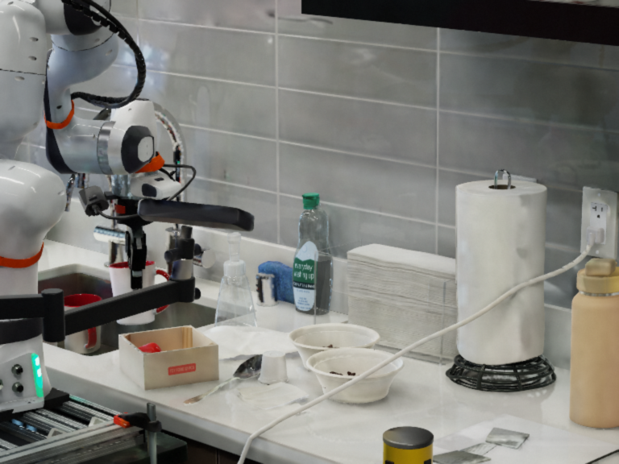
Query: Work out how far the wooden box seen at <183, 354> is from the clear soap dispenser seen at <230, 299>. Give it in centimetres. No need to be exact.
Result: 29
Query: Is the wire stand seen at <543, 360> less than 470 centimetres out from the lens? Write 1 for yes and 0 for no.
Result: 1
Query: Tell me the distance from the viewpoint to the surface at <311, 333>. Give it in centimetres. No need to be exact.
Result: 310
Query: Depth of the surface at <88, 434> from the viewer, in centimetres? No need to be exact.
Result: 274
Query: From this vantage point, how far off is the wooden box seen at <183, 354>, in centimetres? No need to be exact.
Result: 295
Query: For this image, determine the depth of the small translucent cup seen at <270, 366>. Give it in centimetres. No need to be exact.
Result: 296
